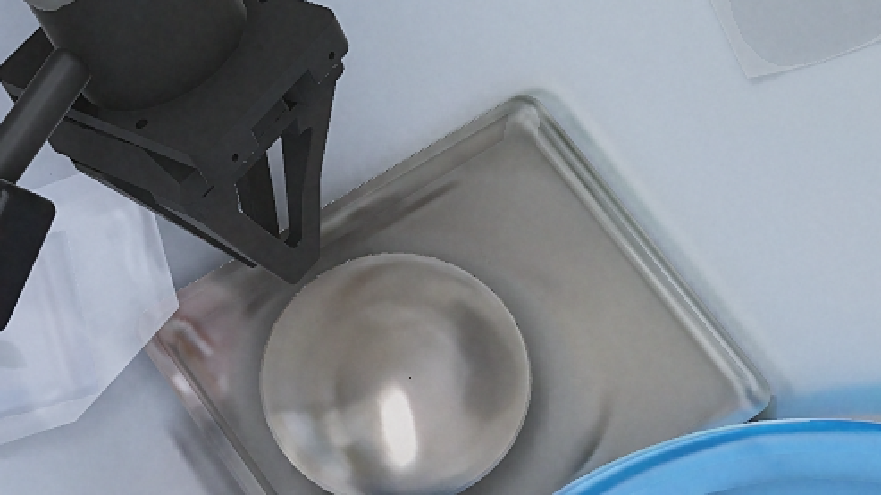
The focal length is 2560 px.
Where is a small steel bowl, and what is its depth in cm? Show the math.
Location: (335, 376)
Edges: (259, 373), (530, 373)
Apparent size = 530 - 259 = 271 px
Physical size ≈ 9.0 cm
Distance from the camera = focal length * physical size / apparent size = 2560 * 9.0 / 271 = 85.0 cm
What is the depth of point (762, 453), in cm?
82.6
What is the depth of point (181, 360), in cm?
86.5
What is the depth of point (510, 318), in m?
0.86
